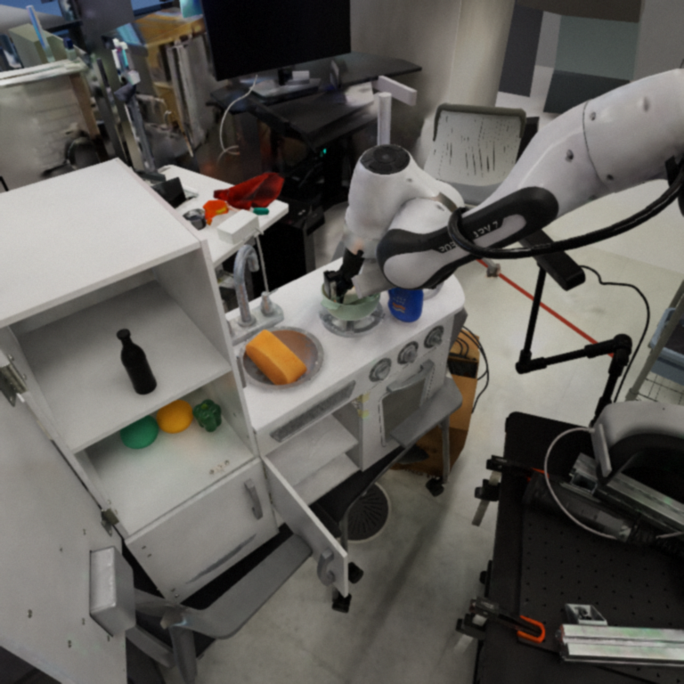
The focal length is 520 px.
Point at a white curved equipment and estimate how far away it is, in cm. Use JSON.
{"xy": [617, 428], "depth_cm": 86.6}
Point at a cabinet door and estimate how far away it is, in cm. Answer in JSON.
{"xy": [322, 547], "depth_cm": 89.9}
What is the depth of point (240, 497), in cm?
97.2
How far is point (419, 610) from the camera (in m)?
1.50
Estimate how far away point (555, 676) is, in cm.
72.8
